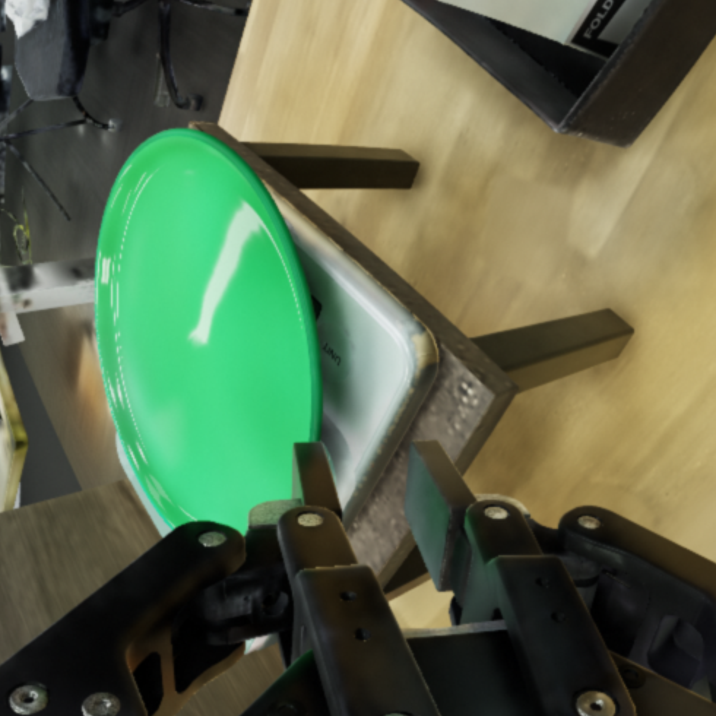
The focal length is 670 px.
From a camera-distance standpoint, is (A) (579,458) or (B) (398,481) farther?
(A) (579,458)

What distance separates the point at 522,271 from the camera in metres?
0.35

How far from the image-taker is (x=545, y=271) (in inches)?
13.54

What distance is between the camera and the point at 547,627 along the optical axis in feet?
0.29

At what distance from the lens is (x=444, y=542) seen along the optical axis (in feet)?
0.46

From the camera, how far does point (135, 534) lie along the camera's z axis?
59.5cm

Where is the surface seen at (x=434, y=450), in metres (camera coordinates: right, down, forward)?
(0.019, 0.023, 0.164)

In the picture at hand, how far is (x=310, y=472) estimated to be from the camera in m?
0.15

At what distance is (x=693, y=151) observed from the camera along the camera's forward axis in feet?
0.89

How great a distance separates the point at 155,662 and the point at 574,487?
0.30 meters

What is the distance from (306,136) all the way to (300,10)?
9.5 centimetres

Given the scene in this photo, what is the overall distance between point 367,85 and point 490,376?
0.27m

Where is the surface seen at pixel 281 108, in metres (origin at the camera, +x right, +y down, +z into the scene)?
(-0.053, -0.187, 0.477)

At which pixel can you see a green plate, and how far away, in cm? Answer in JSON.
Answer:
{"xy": [187, 228], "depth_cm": 25.4}

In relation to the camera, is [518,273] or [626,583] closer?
[626,583]

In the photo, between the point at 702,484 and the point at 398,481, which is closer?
the point at 398,481

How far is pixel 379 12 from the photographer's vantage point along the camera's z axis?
0.39m

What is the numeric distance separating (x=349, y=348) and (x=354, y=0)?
0.29 meters
